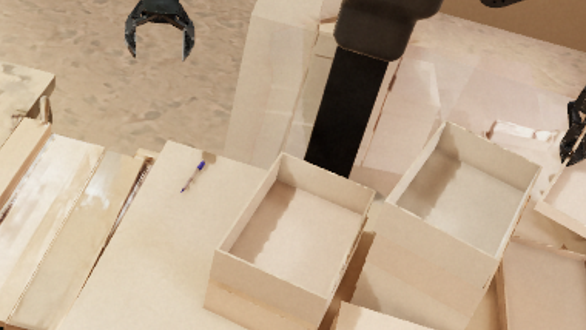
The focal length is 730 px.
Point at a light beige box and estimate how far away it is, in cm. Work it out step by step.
Position in the image: (295, 210)
Endpoints: (242, 211), (346, 258)
Apparent size = sqrt((346 - 242)^2 + (258 - 211)^2) = 114 px
True size ≈ 24.8 cm
Depth = focal length * true size / apparent size = 730 * 24.8 / 114 = 158.8 cm
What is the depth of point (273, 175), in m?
1.659
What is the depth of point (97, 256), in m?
1.587
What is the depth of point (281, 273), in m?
1.493
